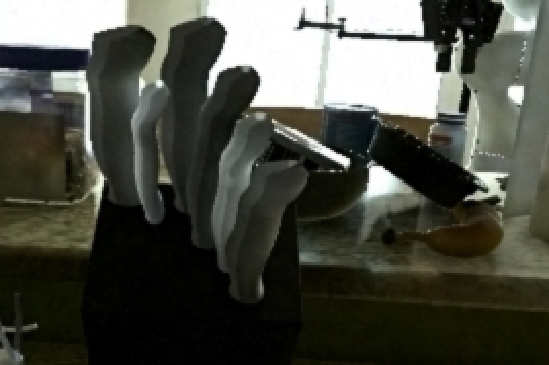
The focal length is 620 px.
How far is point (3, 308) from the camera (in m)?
0.634
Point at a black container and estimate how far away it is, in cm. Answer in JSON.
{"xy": [400, 160], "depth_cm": 69.7}
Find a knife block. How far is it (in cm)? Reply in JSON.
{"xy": [209, 351], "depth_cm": 39.1}
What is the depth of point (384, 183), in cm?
91.6
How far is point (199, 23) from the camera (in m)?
0.326
